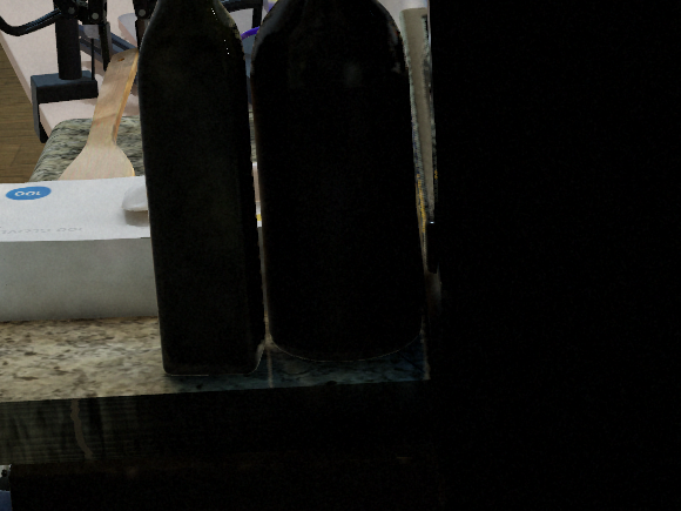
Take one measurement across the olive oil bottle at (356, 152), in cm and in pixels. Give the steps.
True span ≈ 8.8 cm
Opposite edges: (256, 158), (413, 149)
Span in pixels = √((413 − 256)² + (158 − 149)²) = 157 px
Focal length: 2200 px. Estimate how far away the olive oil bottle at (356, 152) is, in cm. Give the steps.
Distance = focal length × true span ÷ span in pixels = 2200 × 8.8 ÷ 157 = 123.3 cm
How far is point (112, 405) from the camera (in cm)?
121.6
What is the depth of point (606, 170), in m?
1.18
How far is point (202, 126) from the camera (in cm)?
118.5
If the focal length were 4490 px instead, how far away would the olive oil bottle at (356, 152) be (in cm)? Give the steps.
Distance = focal length × true span ÷ span in pixels = 4490 × 8.8 ÷ 157 = 251.7 cm
